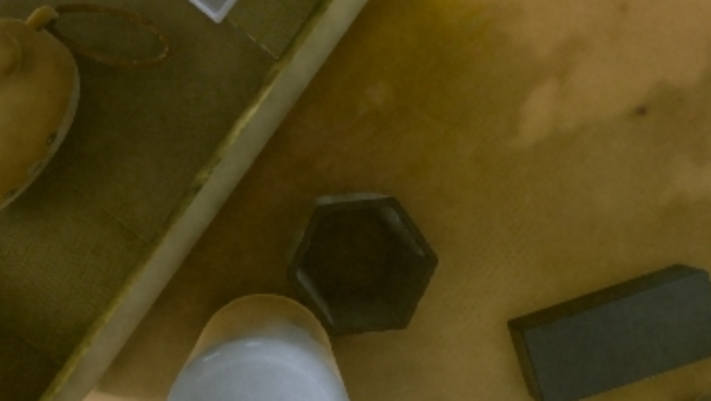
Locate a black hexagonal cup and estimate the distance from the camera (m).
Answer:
(349, 276), 0.193 m

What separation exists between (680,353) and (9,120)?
0.23m

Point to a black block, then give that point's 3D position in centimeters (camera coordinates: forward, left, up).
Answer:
[554, 357], at (19.8, -6.7, -5.5)

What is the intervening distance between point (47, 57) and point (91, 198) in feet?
0.18

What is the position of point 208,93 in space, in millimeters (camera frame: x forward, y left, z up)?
(188, 52, 37)

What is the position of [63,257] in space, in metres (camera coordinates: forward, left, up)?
(0.183, 0.104, -0.020)

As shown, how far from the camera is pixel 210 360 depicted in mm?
137

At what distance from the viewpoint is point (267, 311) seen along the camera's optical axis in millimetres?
170

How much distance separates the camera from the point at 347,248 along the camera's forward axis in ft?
0.63

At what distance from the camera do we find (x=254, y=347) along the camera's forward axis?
0.14 metres

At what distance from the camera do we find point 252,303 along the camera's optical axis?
7.15 inches

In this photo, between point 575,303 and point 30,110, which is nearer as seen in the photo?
point 30,110

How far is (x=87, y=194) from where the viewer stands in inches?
7.24

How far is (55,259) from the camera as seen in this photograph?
0.18m

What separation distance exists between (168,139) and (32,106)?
0.05m

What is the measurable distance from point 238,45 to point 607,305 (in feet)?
0.51

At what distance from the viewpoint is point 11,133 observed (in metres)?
0.14
